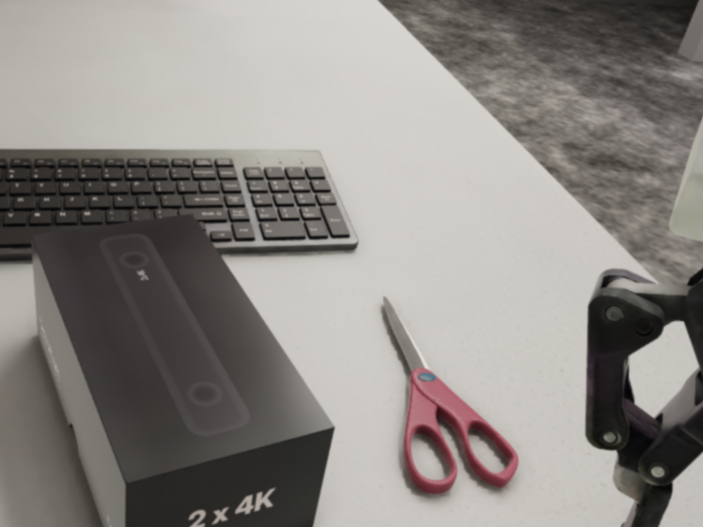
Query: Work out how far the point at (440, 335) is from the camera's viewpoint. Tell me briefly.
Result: Estimated at 58.9 cm.
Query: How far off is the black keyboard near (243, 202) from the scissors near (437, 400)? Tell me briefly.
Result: Best guess: 24.5 cm.
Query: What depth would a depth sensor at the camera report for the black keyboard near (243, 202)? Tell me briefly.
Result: The depth is 66.5 cm.
